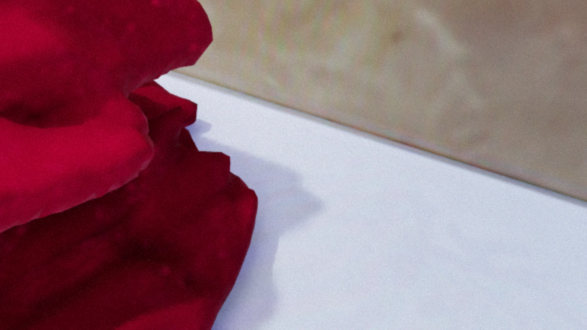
Which object, the point at x=189, y=153 or the point at x=136, y=163, has more distance to the camera?
Answer: the point at x=189, y=153
How far is the point at x=92, y=223 from me, looking through this camera?
Answer: about 6.9 inches
For this image, determine the depth of the point at x=251, y=226.
Answer: about 7.9 inches
